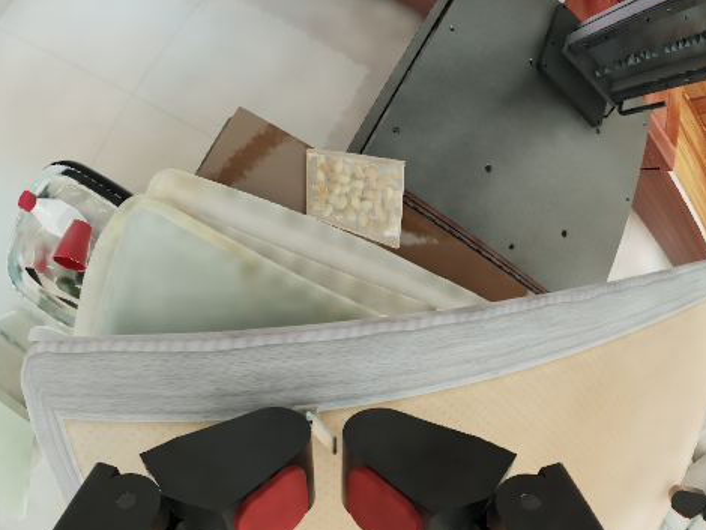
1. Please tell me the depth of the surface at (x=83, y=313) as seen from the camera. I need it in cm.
22.5 cm
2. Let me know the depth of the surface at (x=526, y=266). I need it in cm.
53.0 cm
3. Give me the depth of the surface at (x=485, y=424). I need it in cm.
17.8 cm
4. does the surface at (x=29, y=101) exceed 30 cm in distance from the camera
yes
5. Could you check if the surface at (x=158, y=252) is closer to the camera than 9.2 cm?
no
